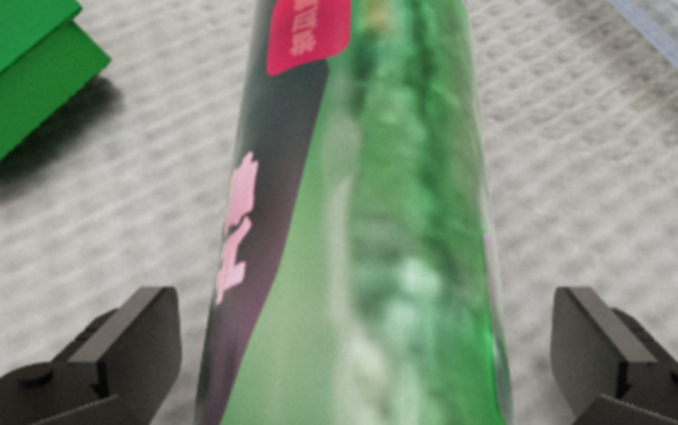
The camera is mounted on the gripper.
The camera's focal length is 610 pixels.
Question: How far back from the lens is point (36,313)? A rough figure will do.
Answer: 18 centimetres.

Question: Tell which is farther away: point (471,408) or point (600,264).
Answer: Point (600,264), by depth.

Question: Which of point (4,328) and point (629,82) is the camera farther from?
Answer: Point (629,82), I'd say.

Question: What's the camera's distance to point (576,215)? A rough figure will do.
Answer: Estimated at 18 centimetres.

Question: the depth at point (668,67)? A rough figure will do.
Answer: Approximately 21 centimetres.

